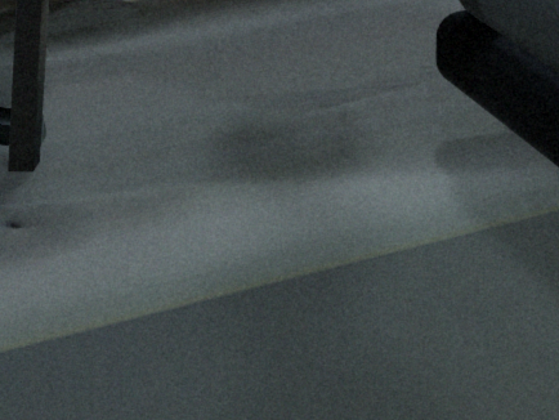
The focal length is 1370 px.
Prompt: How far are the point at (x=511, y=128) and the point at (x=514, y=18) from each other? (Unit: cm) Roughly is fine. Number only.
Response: 9

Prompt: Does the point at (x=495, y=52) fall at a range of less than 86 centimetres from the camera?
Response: No

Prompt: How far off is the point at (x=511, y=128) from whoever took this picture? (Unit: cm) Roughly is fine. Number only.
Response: 113

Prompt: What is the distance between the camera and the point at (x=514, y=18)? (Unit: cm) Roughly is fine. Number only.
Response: 110

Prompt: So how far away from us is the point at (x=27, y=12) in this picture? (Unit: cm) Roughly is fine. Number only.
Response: 118

